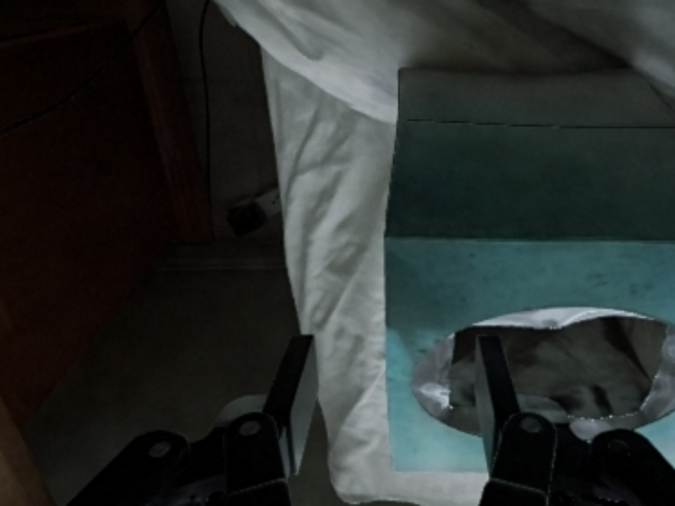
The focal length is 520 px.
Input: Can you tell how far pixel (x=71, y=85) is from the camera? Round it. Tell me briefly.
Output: It's roughly 65 cm from the lens.
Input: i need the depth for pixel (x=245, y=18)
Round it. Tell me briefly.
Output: Roughly 27 cm.
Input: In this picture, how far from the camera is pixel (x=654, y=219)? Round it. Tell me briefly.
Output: It's 13 cm away.
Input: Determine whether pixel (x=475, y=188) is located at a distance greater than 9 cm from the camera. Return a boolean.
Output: true
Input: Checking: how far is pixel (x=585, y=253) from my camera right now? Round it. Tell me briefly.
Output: The camera is 13 cm from pixel (x=585, y=253).
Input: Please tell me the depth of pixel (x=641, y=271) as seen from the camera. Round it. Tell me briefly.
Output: Around 13 cm.
